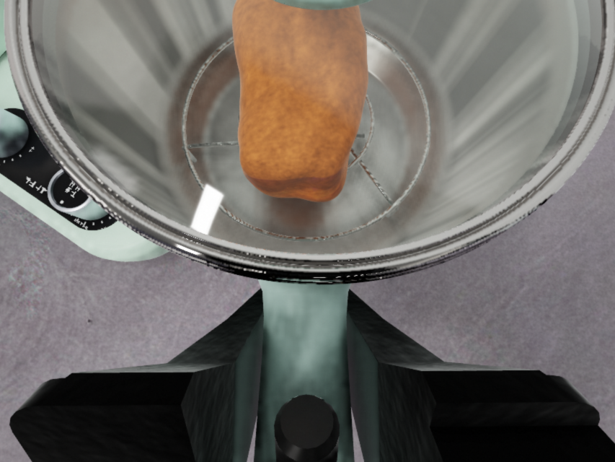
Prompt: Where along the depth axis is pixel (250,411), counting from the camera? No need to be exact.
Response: 9 cm.

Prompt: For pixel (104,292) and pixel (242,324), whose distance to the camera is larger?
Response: Pixel (104,292).

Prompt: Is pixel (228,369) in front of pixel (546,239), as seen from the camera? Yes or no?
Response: Yes.

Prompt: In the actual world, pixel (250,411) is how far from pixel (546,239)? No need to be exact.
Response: 29 cm.

